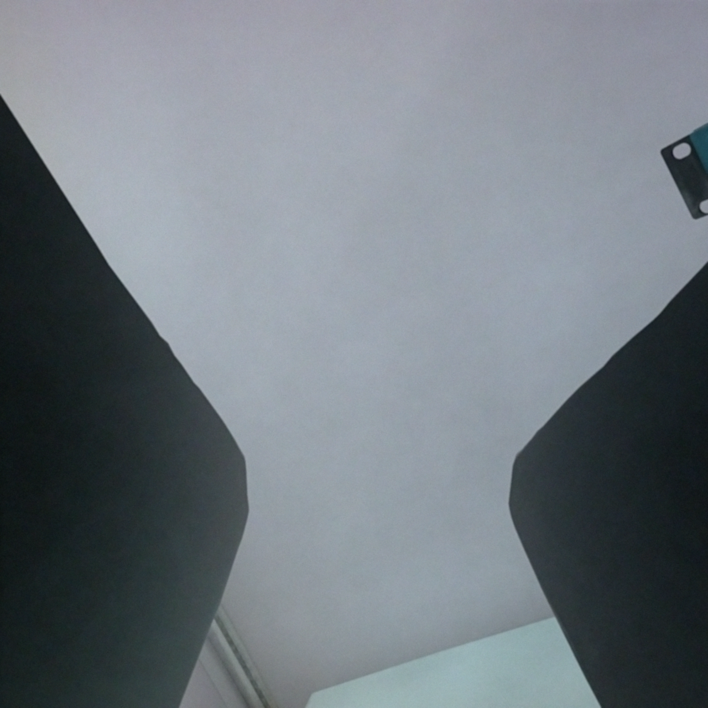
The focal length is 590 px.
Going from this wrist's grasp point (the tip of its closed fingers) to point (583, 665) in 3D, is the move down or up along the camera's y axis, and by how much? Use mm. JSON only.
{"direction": "down", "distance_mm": 22}

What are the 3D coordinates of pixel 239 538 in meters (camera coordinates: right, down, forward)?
(-0.017, 0.027, 0.088)

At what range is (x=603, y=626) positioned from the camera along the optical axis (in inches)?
2.40

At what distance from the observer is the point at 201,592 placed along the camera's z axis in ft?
0.23

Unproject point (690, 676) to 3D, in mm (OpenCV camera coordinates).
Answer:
(26, 25, 46)

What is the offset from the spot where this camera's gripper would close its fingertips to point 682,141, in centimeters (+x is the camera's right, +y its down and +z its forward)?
(16.3, -12.0, 21.0)

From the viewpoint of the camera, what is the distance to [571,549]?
69 mm

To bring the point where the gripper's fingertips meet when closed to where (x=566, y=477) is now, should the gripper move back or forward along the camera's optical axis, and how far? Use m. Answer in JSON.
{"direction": "back", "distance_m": 0.020}

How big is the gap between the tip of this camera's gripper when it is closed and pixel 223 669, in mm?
652

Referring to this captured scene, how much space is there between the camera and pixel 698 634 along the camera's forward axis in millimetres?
45

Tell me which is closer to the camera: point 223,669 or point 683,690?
point 683,690

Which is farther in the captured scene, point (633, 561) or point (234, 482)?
point (234, 482)

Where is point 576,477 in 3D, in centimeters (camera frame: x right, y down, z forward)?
(2.5, 1.4, 6.7)

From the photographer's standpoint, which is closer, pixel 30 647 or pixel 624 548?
pixel 30 647

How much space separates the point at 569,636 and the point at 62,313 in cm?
6.5

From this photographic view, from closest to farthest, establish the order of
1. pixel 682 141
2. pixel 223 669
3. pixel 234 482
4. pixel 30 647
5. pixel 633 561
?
pixel 30 647 < pixel 633 561 < pixel 234 482 < pixel 682 141 < pixel 223 669

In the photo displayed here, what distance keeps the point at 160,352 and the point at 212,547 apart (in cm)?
3.1

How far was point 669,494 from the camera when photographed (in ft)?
0.16

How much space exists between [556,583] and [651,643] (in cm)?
2.3

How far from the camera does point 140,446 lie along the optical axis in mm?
50

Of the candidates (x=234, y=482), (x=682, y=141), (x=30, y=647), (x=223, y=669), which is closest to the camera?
(x=30, y=647)

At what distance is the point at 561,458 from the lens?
0.234 feet

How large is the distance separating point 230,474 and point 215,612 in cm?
1.7

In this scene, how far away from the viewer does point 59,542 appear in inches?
1.47

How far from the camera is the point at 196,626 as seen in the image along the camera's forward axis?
0.221ft

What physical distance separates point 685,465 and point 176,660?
0.05m

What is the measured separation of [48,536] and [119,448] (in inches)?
0.40
